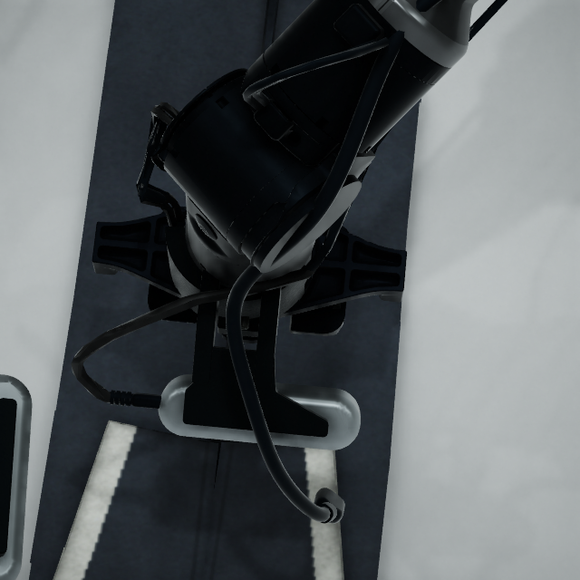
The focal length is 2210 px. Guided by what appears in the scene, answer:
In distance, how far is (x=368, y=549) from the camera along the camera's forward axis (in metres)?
1.105

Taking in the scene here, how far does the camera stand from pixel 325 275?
1027 millimetres

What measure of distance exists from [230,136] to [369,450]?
0.301 meters

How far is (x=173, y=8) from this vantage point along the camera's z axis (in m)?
1.188

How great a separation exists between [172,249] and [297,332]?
3.47 inches

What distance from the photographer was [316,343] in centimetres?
113.5

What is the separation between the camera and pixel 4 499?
0.859 meters

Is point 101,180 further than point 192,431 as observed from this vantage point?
Yes

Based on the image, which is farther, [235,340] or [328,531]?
[328,531]

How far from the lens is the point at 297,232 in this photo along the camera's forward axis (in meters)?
0.865

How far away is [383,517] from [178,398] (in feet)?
0.595

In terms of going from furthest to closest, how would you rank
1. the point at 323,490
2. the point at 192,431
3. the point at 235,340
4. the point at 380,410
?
the point at 380,410
the point at 323,490
the point at 192,431
the point at 235,340

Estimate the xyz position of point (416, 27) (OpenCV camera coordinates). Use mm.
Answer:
(48, -99, 835)

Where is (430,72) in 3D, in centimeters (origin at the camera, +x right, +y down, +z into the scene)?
(5.4, -8.4, 84.9)

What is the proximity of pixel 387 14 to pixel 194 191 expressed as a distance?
0.352 feet

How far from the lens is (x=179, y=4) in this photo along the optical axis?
3.902 feet

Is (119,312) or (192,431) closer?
(192,431)

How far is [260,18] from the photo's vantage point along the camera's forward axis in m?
1.187

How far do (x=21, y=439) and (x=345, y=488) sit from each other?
27.5 cm

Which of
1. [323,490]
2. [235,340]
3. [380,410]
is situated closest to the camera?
[235,340]

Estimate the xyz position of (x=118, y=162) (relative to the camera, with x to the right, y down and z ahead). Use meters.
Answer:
(-0.090, -0.067, 1.163)

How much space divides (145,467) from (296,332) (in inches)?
4.97

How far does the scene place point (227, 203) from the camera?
865 mm
